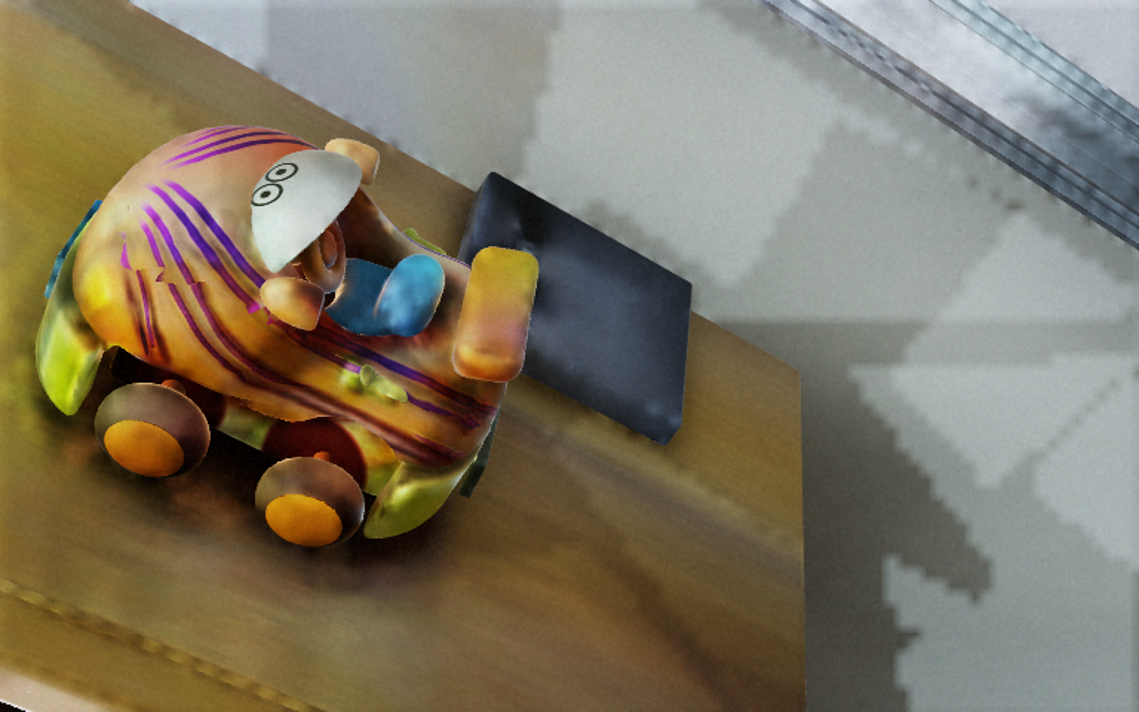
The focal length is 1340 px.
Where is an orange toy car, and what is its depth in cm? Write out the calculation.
Location: (275, 324)
Edges: (75, 231), (498, 418)
Size in the image = √((498 − 75)² + (418 − 231)²) = 462 px
Actual size ≈ 12.2 cm
Depth = focal length × actual size ÷ size in the image = 1340 × 12.2 ÷ 462 = 35.4 cm
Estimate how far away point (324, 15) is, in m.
0.51
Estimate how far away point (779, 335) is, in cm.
59.4
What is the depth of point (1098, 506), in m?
0.64
